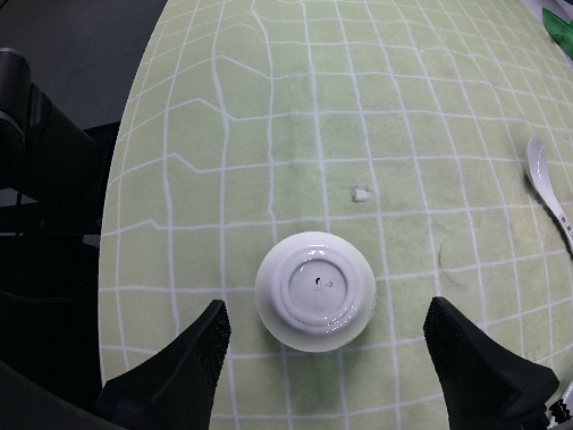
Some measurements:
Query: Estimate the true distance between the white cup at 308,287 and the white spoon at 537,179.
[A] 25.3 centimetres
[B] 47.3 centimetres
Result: A
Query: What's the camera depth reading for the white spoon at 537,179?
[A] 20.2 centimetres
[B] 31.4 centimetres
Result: A
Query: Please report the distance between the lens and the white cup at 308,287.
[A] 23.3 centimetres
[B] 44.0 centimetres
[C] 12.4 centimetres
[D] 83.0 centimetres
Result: C
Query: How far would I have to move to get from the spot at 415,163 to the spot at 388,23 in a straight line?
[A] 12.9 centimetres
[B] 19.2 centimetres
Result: B
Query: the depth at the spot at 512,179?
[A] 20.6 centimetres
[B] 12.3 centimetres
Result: A
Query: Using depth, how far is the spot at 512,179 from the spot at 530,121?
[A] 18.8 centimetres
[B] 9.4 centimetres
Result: B
